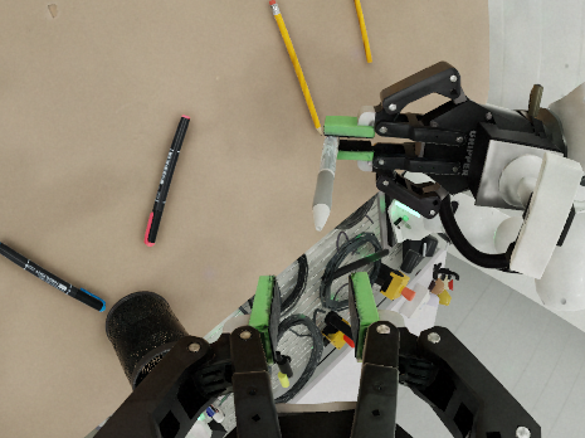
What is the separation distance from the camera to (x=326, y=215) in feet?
0.58

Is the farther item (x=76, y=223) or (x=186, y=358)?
(x=76, y=223)

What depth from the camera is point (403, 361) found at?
0.349ft

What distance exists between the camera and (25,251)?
0.766 feet

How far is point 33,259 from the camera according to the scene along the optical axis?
0.24 m

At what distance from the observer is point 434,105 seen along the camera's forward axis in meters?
0.58

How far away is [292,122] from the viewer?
387 mm

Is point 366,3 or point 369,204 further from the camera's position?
point 369,204

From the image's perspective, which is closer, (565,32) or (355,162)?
(355,162)

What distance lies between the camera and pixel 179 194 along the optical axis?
32.7 cm

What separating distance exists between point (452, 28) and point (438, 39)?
0.210 feet

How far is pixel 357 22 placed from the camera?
0.39m

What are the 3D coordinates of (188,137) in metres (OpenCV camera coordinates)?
(-0.101, -0.081, 0.311)

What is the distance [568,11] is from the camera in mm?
976

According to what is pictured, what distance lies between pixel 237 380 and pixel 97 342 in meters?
0.31

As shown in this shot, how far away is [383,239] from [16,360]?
0.87 metres

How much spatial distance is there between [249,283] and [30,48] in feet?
1.23

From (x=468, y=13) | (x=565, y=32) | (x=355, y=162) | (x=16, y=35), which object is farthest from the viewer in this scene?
(x=565, y=32)

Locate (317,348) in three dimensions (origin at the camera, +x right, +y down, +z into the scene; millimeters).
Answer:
(69, 356, 873)

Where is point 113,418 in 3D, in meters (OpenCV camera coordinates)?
(-0.057, 0.060, 0.080)

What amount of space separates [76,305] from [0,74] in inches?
9.06

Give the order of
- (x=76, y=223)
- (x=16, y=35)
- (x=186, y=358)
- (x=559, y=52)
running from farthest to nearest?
(x=559, y=52), (x=76, y=223), (x=16, y=35), (x=186, y=358)

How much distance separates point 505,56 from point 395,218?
1.36 metres
